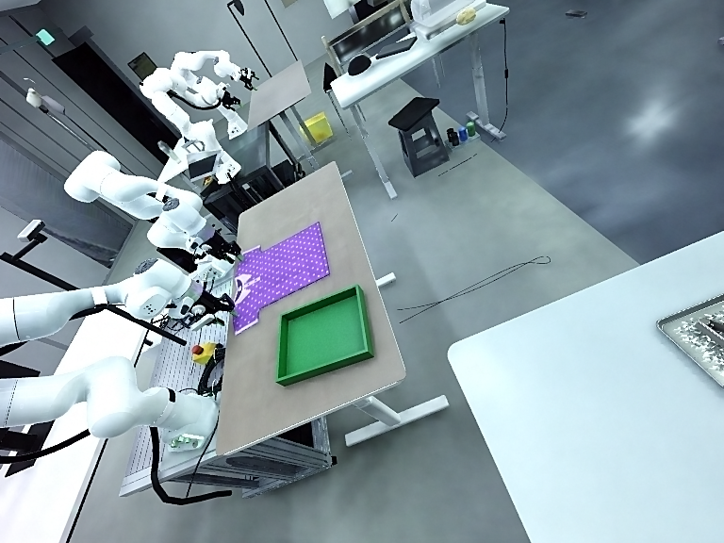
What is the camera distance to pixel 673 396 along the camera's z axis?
534 mm

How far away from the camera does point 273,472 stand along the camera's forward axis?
1334 millimetres

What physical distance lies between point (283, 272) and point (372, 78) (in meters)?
1.61

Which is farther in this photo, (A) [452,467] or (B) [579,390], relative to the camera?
(A) [452,467]

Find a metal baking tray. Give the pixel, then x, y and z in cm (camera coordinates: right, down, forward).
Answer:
(690, 347), at (60.8, 14.0, 56.1)

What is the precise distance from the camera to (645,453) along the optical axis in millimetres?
509

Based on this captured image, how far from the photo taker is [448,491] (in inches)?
50.75

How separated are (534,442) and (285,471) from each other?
1.24 m

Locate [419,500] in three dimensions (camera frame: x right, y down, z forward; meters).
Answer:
(0.251, 0.990, 1.313)

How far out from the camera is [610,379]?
585 millimetres

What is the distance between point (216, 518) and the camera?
1.64 m

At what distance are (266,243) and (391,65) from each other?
1.56 metres

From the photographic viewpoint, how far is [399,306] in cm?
193.2

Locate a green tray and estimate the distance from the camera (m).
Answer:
(310, 341), 0.942 m

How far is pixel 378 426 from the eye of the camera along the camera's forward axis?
1523 millimetres

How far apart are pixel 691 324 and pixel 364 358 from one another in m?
0.68

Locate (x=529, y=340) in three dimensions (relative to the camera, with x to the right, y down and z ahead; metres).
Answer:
(0.378, 0.157, 0.685)

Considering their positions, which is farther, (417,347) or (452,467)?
(417,347)

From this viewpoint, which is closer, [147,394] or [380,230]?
[147,394]

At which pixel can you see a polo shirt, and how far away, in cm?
(263, 276), 124.0 cm
